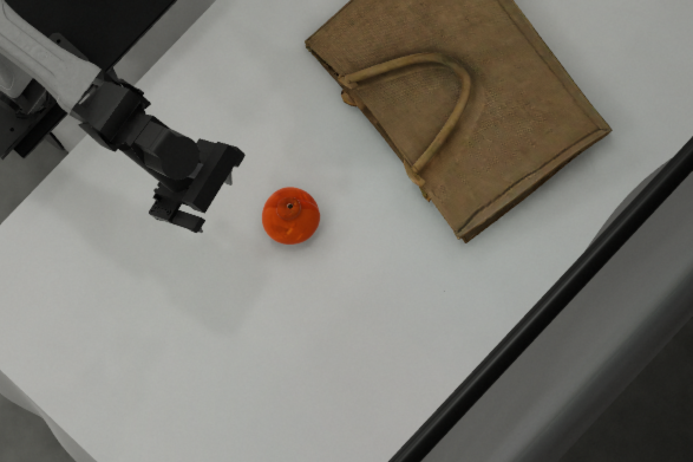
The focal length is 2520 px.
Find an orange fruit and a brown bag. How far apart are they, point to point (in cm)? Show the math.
Orange fruit: pixel (295, 225), depth ≈ 359.2 cm
Brown bag: pixel (503, 140), depth ≈ 359.7 cm
Difference across the image ≈ 32.1 cm
Depth difference = 359.7 - 359.2 = 0.5 cm
Total distance = √(difference across the image² + depth difference²) = √(32.1² + 0.5²) = 32.1 cm
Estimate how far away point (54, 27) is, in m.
3.664
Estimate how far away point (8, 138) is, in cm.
360.4
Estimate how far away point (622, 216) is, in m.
2.527
